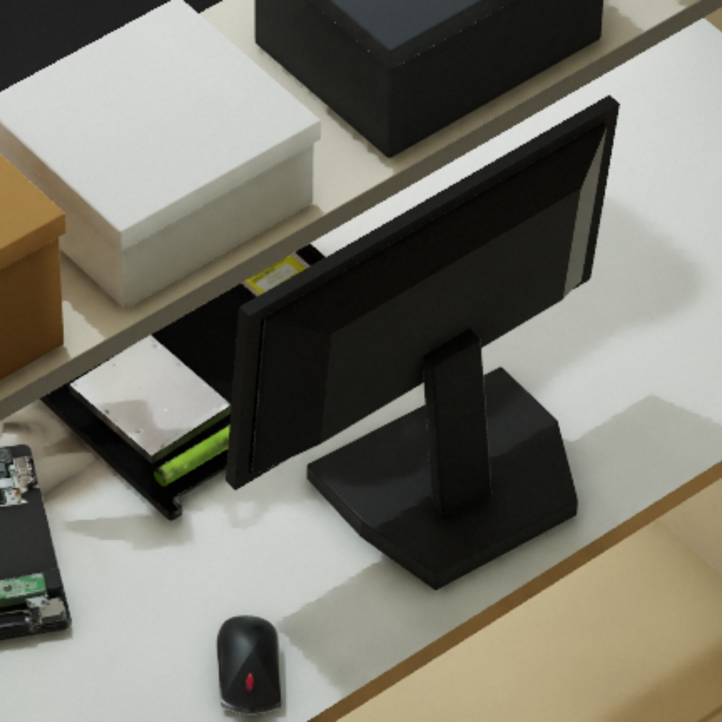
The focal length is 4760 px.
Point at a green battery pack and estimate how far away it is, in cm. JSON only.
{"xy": [211, 448], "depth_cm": 466.2}
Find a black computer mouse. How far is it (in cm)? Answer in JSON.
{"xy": [241, 689], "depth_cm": 445.6}
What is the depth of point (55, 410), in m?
4.701
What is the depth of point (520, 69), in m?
4.064
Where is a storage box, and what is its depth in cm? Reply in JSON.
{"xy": [216, 144], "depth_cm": 388.9}
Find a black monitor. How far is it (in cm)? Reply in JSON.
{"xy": [375, 350], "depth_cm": 439.6}
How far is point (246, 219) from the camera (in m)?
3.930
